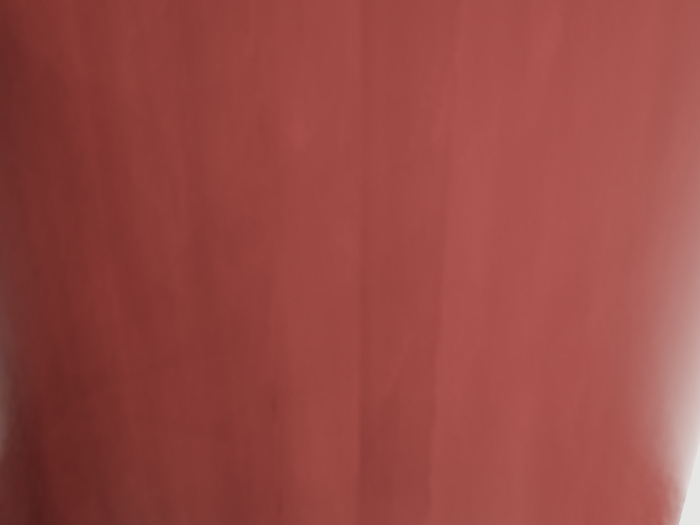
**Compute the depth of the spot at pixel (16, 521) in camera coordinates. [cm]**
7.2 centimetres

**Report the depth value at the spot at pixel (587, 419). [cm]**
6.2 centimetres

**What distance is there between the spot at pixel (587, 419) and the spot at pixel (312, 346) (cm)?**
1.9 centimetres

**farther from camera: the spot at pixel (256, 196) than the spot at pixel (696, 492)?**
no

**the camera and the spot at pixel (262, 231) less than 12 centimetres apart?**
yes

